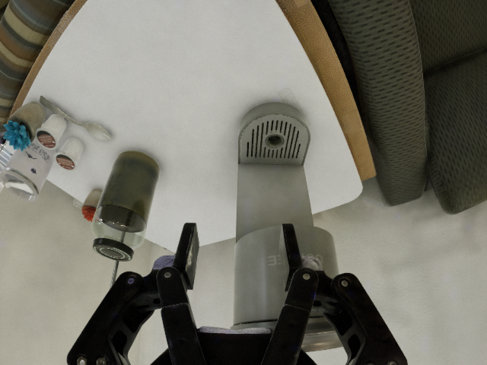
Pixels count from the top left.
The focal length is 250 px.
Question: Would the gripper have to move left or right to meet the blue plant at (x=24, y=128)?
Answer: left

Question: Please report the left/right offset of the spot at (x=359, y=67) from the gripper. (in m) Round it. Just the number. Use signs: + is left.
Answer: -0.20

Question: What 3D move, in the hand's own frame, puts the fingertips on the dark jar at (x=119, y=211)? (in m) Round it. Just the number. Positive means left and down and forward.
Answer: (+0.18, +0.10, +0.14)

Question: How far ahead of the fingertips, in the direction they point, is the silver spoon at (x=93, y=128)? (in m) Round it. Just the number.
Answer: 0.24

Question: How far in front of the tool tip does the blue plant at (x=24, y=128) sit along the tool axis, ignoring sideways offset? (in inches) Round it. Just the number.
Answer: 6

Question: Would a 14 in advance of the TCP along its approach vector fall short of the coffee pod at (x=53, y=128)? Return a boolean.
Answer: False

